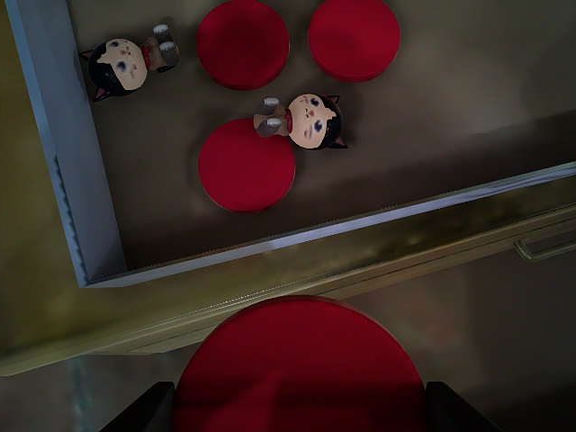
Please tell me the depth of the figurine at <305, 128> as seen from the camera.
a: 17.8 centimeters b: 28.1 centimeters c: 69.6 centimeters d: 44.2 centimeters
b

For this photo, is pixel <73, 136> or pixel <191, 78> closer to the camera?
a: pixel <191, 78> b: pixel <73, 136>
b

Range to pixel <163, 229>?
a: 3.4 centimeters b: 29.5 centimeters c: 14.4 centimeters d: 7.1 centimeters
b

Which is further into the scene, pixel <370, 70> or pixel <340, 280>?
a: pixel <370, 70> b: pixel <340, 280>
b

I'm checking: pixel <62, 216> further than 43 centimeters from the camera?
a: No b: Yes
a

